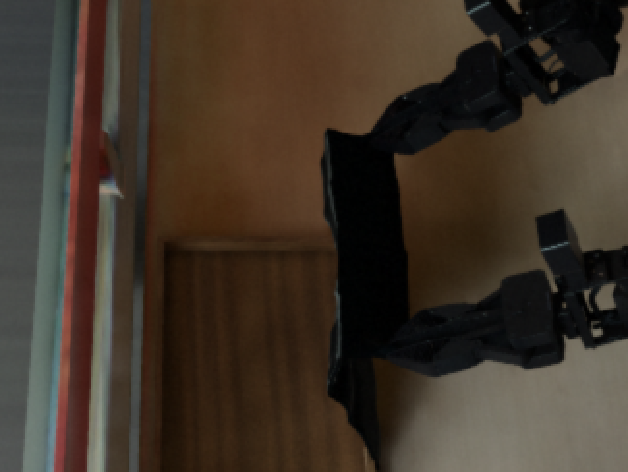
Estimate the camera's range to the black towel seen at (356, 169). Answer in metres. No need to be exact.
roughly 2.0 m

How far apart, point to point, are the spot at pixel (26, 213) and the spot at pixel (524, 459)? Answer in metres. No need to be exact.
roughly 1.4 m

How far is the spot at pixel (250, 173) from me, looking through this camera? Answer in metres. No need to be exact.
roughly 2.3 m

Which is farther away in this picture, the spot at pixel (6, 109) or the spot at pixel (607, 47)?
the spot at pixel (6, 109)

the spot at pixel (0, 407) further than 5 m from cam
(Y/N)
N

